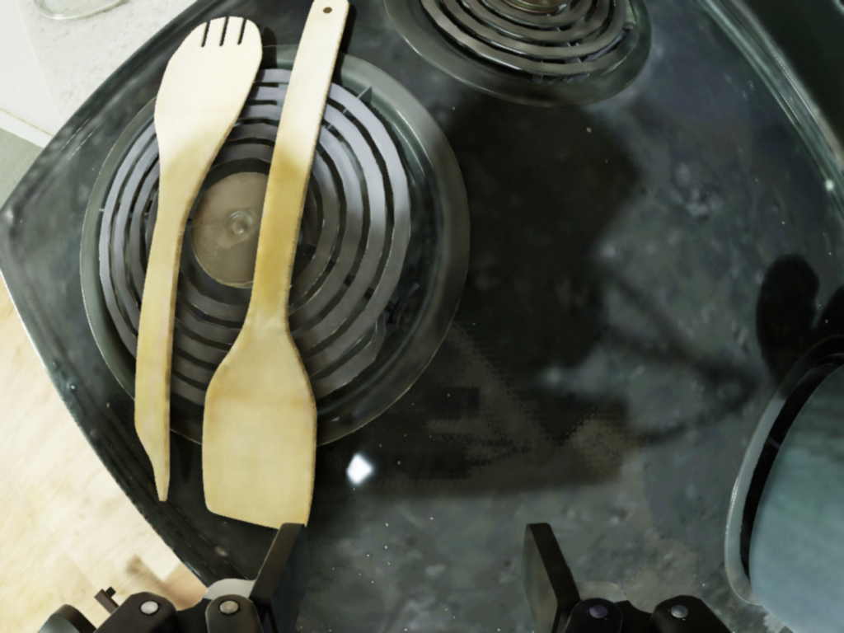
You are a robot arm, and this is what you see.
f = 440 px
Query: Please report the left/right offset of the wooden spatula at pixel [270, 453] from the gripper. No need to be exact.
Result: left by 3 in
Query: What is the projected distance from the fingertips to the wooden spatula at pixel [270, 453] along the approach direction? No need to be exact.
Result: 3 in
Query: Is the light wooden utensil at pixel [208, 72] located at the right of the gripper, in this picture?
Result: no
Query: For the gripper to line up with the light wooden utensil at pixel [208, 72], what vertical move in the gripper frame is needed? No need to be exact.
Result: up by 8 in
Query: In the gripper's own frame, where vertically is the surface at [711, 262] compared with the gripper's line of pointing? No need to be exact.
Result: up by 4 in
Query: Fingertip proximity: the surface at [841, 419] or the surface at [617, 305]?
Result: the surface at [617, 305]
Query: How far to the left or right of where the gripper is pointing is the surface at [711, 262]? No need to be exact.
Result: right by 7 in
